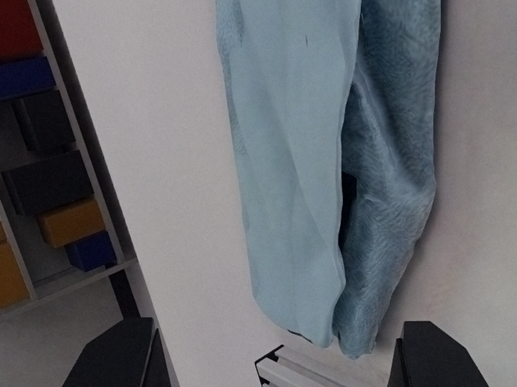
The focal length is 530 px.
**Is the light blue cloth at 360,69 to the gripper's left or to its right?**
Right.

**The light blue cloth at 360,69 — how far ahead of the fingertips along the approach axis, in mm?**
Approximately 91 millimetres.

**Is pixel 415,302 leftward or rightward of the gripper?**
Right.

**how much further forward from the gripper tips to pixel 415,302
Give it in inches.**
Approximately 2.8 inches.

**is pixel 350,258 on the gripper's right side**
Yes.

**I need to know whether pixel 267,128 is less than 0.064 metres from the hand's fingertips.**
No.

